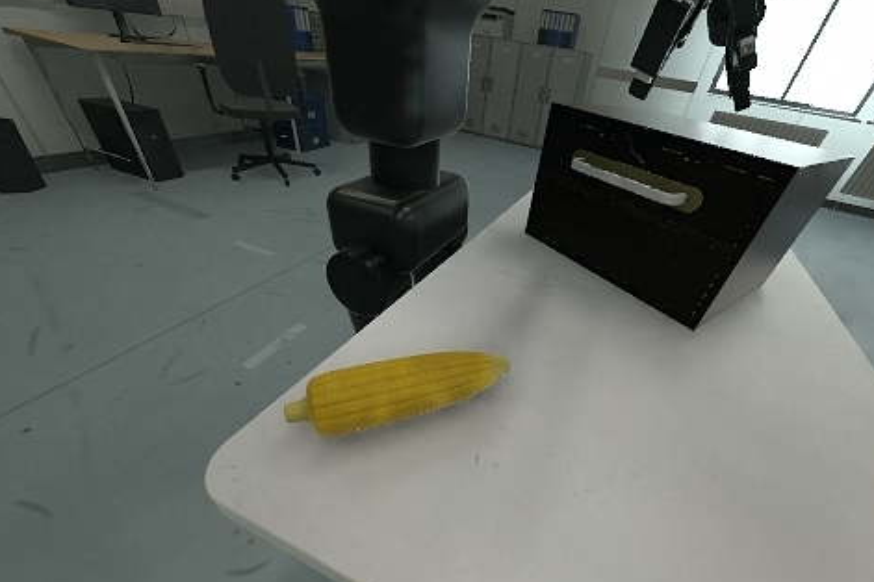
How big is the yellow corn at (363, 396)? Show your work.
Real span ≈ 19.0 cm
Edges: (283, 414), (509, 364)
Span in pixels = √((509 - 283)² + (414 - 364)²) = 231 px
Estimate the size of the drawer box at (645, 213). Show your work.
Real span ≈ 39.1 cm
Edges: (534, 188), (790, 247)
Span in pixels = √((790 - 534)² + (247 - 188)²) = 263 px
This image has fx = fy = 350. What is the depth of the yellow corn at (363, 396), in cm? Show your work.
Distance = focal length · real span / span in pixels = 350 · 19.0 / 231 = 28.8 cm
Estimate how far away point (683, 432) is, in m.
0.339
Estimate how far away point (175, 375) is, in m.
1.231
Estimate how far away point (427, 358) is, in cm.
30.1
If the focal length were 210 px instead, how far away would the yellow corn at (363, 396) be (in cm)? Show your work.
Distance = focal length · real span / span in pixels = 210 · 19.0 / 231 = 17.3 cm
